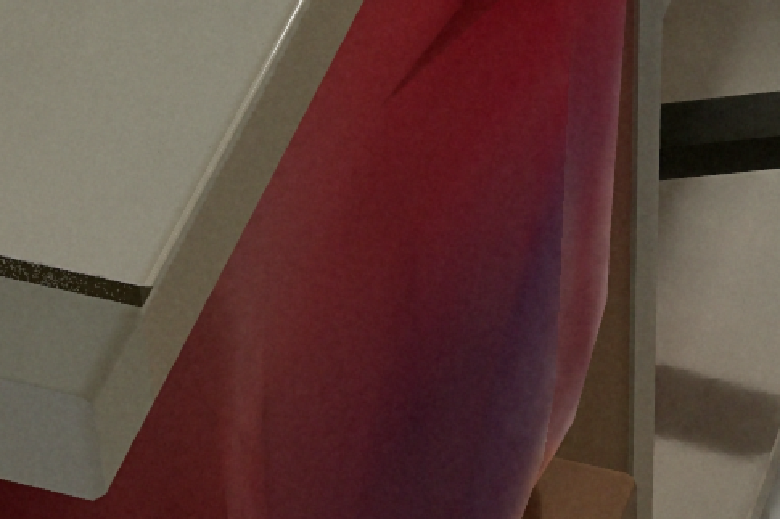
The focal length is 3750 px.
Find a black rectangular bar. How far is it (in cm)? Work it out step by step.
Position in the image: (718, 150)
Endpoints: (762, 93), (770, 168)
Apparent size = sqrt((770 - 762)**2 + (168 - 93)**2) = 75 px
Actual size ~ 2.7 cm
Distance from the camera = focal length * actual size / apparent size = 3750 * 2.7 / 75 = 135.0 cm
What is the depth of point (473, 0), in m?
0.742
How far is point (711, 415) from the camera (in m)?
1.334
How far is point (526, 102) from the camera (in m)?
0.767
